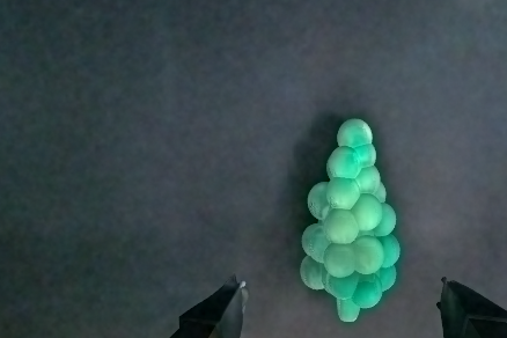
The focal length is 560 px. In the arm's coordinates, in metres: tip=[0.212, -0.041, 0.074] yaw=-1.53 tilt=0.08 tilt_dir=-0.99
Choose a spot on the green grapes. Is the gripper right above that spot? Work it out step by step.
Green grapes: at (337, 259)
Where the gripper would land: (338, 262)
Offset right in the picture ≈ -0.001 m
Offset up in the picture ≈ 0.001 m
Picture right, in the arm's axes = (cos(yaw), sin(yaw)) = (cos(-1.53), sin(-1.53)) = (0.041, -0.999)
Picture up, in the arm's axes = (-sin(yaw), cos(yaw)) = (0.999, 0.041)
Move = offset right × picture right + offset up × picture up = -0.001 × (0.041, -0.999) + 0.001 × (0.999, 0.041) = (0.001, 0.001) m
New position = tip + move = (0.212, -0.041) + (0.001, 0.001) = (0.213, -0.040) m
Distance to move = √(0.001² + 0.001²) = 0.001 m
Lined up (within 0.02 m)? 0.001 < 0.02, so yes
